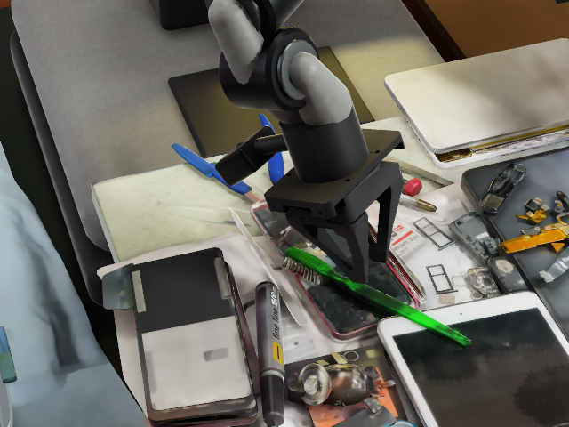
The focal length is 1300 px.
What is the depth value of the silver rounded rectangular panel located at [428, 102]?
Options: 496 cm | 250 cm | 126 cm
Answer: 126 cm
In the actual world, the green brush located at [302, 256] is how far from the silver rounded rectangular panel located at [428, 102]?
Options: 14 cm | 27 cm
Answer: 27 cm
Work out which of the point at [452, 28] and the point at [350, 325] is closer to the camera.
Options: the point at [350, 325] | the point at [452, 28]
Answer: the point at [350, 325]
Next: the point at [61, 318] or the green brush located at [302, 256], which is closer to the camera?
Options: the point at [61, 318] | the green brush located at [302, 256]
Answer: the green brush located at [302, 256]
